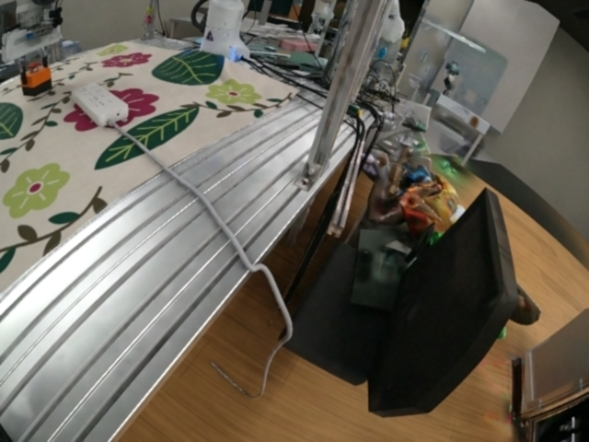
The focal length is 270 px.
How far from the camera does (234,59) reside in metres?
0.755

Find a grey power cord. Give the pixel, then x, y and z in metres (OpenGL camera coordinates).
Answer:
[283, 308], at (-0.013, -0.103, -0.309)

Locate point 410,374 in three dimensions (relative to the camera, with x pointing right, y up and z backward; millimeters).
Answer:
(205, -269, -394)

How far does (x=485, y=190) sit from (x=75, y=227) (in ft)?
2.414

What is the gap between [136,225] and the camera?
300mm

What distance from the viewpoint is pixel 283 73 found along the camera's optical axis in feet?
2.877

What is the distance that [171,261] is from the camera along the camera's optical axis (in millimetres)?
281

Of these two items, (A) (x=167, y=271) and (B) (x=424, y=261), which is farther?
(B) (x=424, y=261)

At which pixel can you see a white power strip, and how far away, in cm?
[98, 95], 44.7 cm

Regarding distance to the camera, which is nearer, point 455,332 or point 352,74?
point 352,74

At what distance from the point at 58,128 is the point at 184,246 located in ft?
1.379

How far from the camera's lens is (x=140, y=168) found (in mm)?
367

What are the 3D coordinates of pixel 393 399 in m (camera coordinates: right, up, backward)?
(0.176, -0.317, -0.388)

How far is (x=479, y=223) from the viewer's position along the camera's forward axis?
45.9 cm

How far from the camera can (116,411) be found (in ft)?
0.519

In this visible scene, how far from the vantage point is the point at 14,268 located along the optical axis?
195 millimetres

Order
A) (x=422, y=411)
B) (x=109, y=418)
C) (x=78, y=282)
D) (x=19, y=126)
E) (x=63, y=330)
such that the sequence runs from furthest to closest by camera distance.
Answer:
(x=19, y=126), (x=422, y=411), (x=78, y=282), (x=63, y=330), (x=109, y=418)

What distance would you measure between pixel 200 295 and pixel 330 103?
304 millimetres

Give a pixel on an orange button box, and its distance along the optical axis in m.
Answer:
(34, 76), 0.411 m

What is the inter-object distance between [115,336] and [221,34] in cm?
82.0
